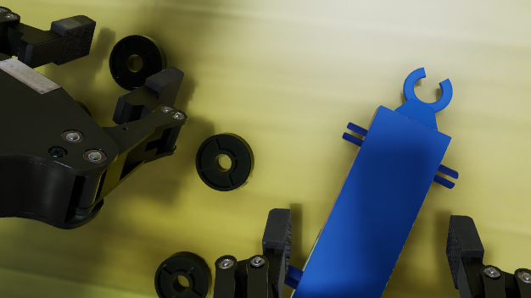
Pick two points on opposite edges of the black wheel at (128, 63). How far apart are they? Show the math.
Physical size ≈ 2.7 cm
Edges: (112, 76), (158, 43)
Apparent size = √((158 − 112)² + (76 − 43)²) = 57 px
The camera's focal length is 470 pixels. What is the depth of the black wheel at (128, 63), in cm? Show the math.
Distance = focal length × physical size ÷ apparent size = 470 × 2.7 ÷ 57 = 22.3 cm
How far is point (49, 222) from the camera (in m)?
0.142
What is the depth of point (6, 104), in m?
0.142
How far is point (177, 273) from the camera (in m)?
0.222
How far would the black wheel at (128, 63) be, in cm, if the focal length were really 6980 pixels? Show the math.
Distance = focal length × physical size ÷ apparent size = 6980 × 2.7 ÷ 57 = 330.6 cm
